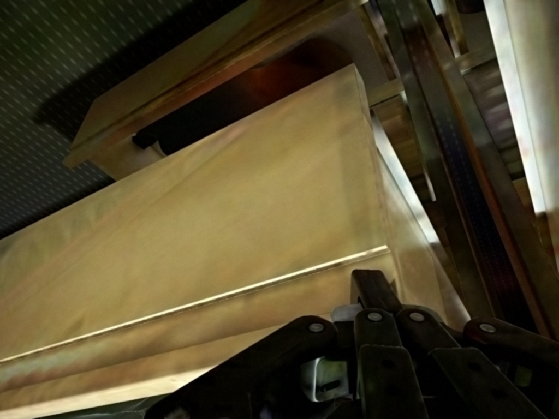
### Which way in the onboard image, up or down, gets the tool pointing at the spot at pixel (390,238)?
Options: down | up
up

### Figure out the distance from the fingertips to the spot at pixel (233,281).
Options: 8.5 centimetres | 16.3 centimetres
8.5 centimetres

### What's the z-distance of the spot at pixel (390,238) from the camera?
Options: 33.7 centimetres | 56.3 centimetres | 20.1 centimetres
20.1 centimetres

### Operator question: is the spot at pixel (390,238) on the right of the gripper?
Options: No | Yes
Yes

### Along the direction of approach, how far does the spot at pixel (125,365) lie ahead of the tips?
Options: 22.9 centimetres | 4.8 centimetres | 10.5 centimetres
4.8 centimetres

### What planar nudge makes the fingers point straight at the spot at pixel (125,365)?
Options: right: 12.4 centimetres / up: 7.0 centimetres | left: 12.4 centimetres / up: 7.0 centimetres | left: 12.4 centimetres / down: 7.0 centimetres | right: 12.4 centimetres / down: 7.0 centimetres
left: 12.4 centimetres / down: 7.0 centimetres

